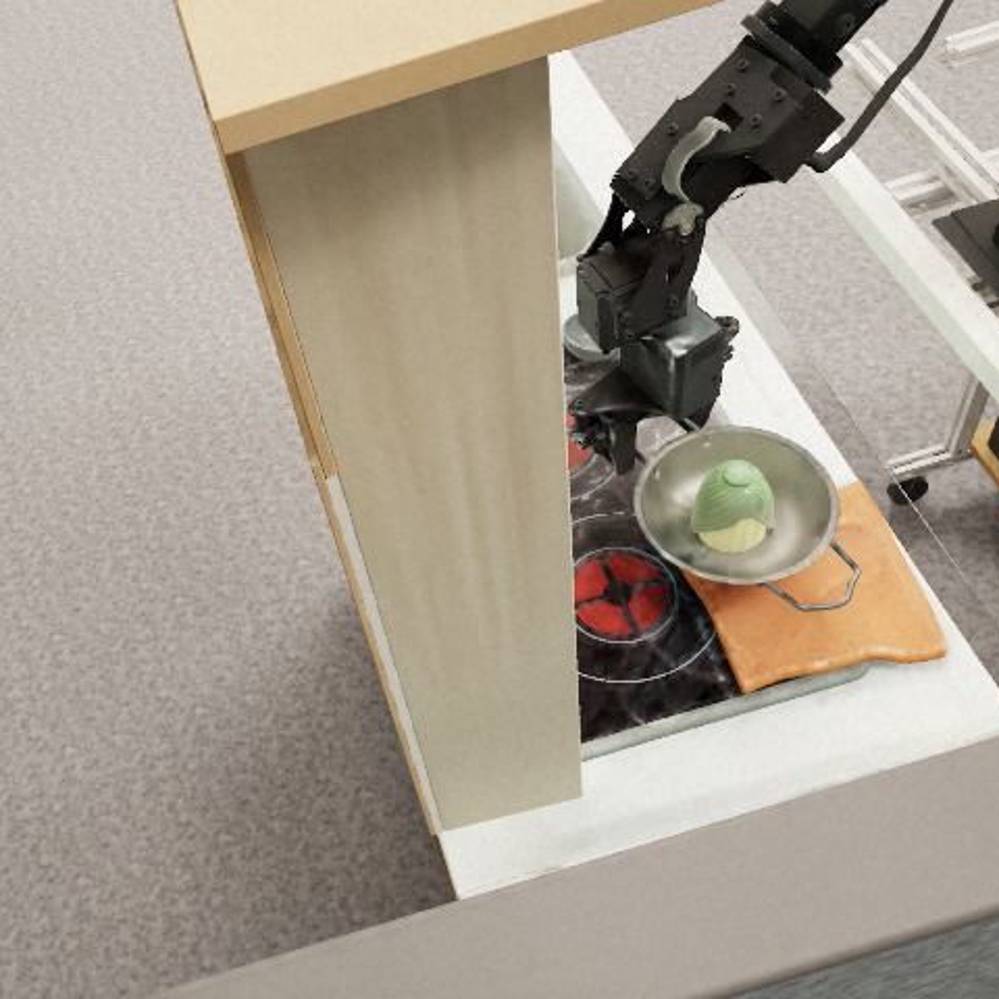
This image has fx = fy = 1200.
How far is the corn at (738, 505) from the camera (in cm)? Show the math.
Actual size ≈ 3.8 cm
Edges: (693, 505), (773, 505)
Apparent size = 773 - 693 = 80 px
Depth = focal length * actual size / apparent size = 1200 * 3.8 / 80 = 57.0 cm
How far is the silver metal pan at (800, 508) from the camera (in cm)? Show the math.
Actual size ≈ 9.9 cm
Edges: (640, 472), (833, 536)
Apparent size = sqrt((833 - 640)^2 + (536 - 472)^2) = 203 px
Depth = focal length * actual size / apparent size = 1200 * 9.9 / 203 = 58.5 cm
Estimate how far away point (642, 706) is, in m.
0.606
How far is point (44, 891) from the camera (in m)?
1.296
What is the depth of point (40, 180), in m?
2.076
